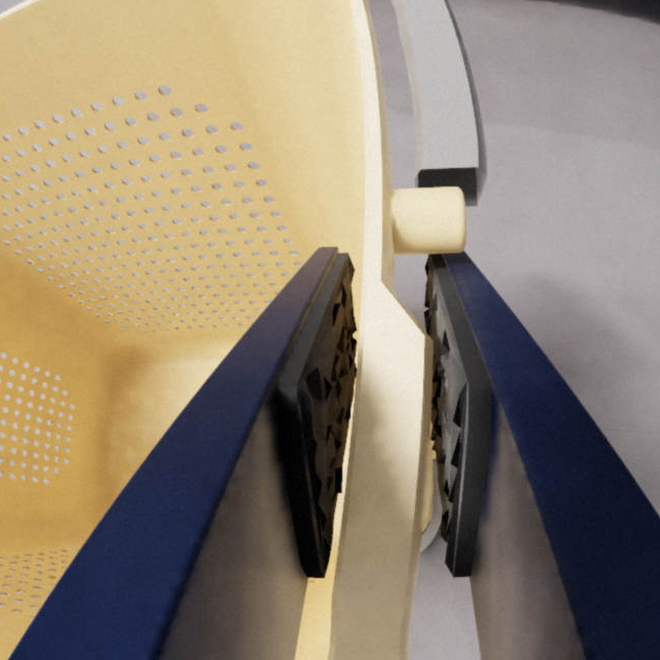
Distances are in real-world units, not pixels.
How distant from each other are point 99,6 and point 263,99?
73 mm

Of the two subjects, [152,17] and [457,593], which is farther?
[457,593]

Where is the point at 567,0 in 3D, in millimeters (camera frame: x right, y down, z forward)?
(476, -702, 780)

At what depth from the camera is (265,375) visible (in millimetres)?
42

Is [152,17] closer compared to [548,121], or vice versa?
[152,17]

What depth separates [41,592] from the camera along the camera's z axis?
0.20 meters

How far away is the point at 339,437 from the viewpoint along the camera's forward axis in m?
0.06

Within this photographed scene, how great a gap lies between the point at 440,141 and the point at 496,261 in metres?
0.58

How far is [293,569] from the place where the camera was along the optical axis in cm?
4.4

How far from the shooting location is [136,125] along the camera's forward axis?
18.9 cm

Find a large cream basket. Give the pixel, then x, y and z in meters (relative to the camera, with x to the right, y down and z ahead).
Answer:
(298, 82), at (-0.013, -0.086, 0.157)

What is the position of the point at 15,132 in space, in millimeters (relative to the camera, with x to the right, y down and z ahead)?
(-152, -92, 188)

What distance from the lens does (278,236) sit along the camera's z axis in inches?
10.33

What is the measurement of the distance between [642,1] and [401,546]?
1.23m

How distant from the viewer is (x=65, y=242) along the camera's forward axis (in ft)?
0.90

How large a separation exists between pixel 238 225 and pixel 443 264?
19.9 centimetres

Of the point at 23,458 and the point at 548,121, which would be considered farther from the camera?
the point at 548,121

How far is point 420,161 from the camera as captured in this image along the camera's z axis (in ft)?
0.23
